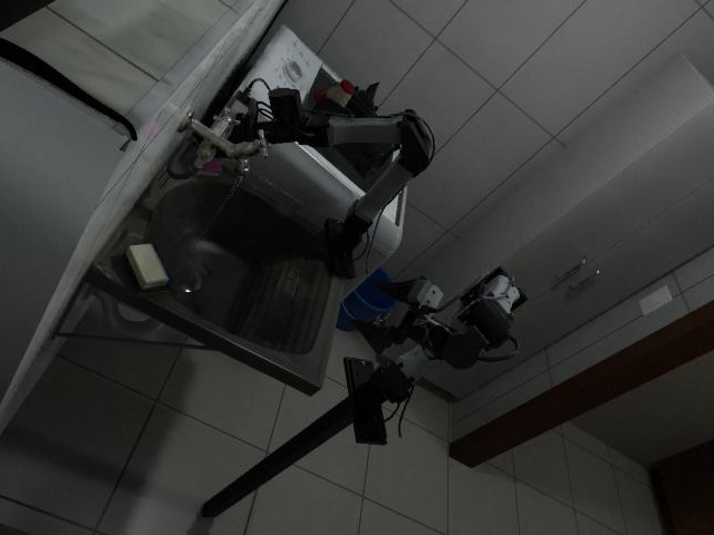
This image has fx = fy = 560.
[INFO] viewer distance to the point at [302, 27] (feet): 6.7
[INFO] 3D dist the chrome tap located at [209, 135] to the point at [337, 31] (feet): 3.7
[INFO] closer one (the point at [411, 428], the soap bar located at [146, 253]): soap bar located at [146, 253]
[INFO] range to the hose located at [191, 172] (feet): 4.0
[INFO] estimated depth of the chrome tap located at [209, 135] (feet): 3.7
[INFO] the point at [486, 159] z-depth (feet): 7.6
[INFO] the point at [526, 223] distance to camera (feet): 7.2
